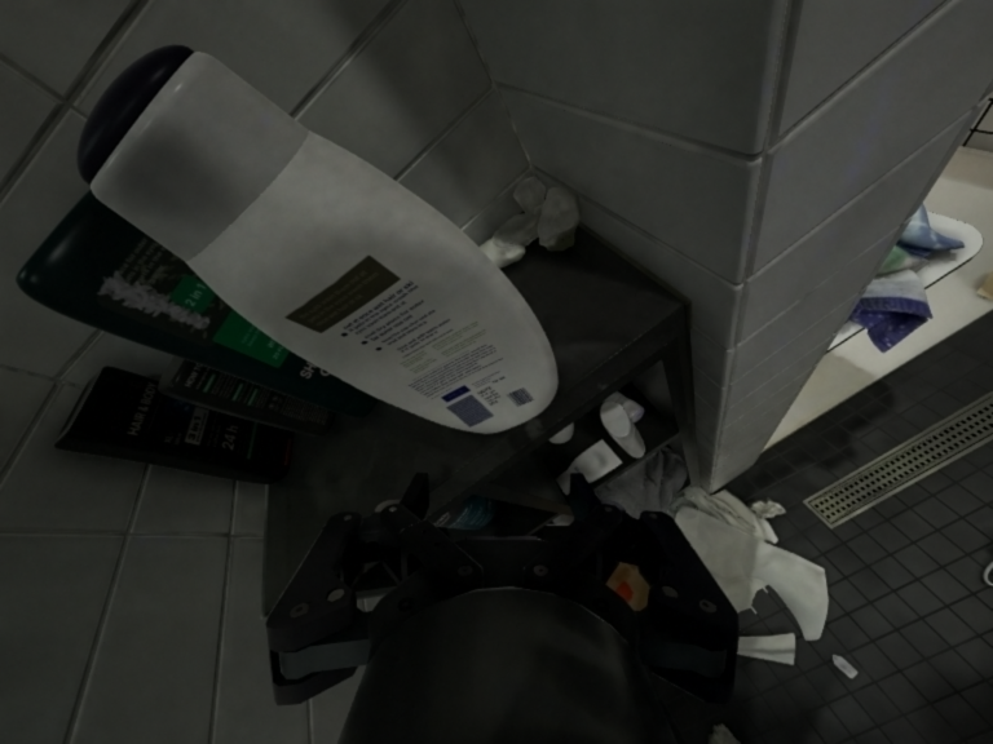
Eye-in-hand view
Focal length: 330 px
[request] Find the offset of pixel x=617, y=207 from the fingertip point, expressed in the gripper frame. Answer in cm. Roughly is fine. Answer in a sentence.
[reply] Head 8 cm to the right, 18 cm up and 5 cm forward.
[request] how much further does the gripper need to advance to be level with pixel x=625, y=403
Answer in cm. Roughly is fine. Tell me briefly.
[reply] Around 26 cm forward.
[request] Is pixel x=711, y=437 within a radius of 20 cm around the gripper fingertips?
[reply] No
[request] How far in front of the end effector tip, along its axis, is the white deodorant stick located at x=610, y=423 (cm)? Roughly is fine. Tell me briefly.
[reply] It's 17 cm.
[request] Tell me which way, left or right, the TCP should go for the white deodorant stick. Tell me briefly.
[reply] Right, that's it.
